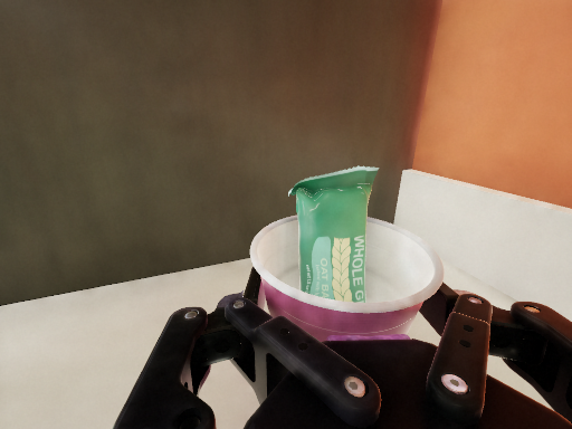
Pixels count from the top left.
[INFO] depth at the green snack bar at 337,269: 147 millimeters
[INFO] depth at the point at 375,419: 61 millimeters
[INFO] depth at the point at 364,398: 61 millimeters
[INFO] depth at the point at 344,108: 321 millimeters
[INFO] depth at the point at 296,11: 264 millimeters
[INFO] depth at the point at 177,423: 61 millimeters
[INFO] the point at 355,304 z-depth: 91 millimeters
